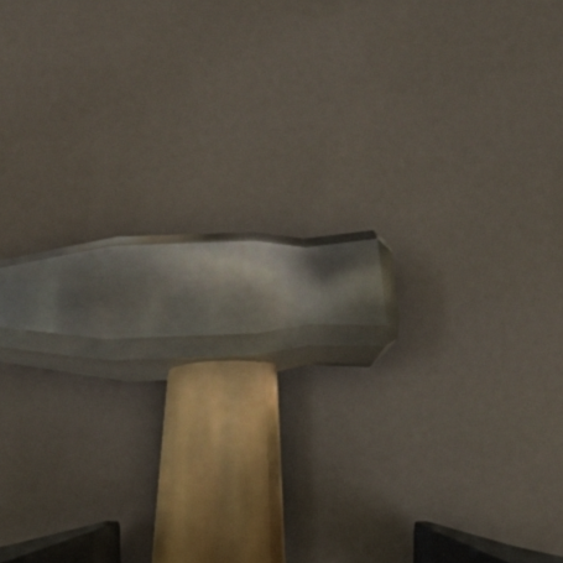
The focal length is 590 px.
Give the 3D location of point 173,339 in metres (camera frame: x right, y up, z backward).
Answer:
(-0.020, -0.011, -0.111)

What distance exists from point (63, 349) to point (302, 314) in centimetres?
4.6

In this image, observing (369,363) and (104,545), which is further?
(369,363)

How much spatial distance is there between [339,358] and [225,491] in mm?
34

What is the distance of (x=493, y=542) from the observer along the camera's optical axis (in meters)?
0.087

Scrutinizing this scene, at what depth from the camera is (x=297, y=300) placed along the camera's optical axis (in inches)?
4.44

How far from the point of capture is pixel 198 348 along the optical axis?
0.112 m

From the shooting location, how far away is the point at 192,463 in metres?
0.110

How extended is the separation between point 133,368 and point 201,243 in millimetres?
28

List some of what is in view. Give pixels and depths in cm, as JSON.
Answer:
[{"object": "hammer", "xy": [214, 345], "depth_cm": 11.1}]

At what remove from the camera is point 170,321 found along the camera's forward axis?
111mm

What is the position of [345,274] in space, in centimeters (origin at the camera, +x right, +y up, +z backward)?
(1.2, 0.1, -11.4)

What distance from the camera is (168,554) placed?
0.348 feet

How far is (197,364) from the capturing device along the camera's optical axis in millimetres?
116

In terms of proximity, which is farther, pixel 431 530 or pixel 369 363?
pixel 369 363

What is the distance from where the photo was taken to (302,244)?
0.117m

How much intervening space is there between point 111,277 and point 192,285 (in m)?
0.016
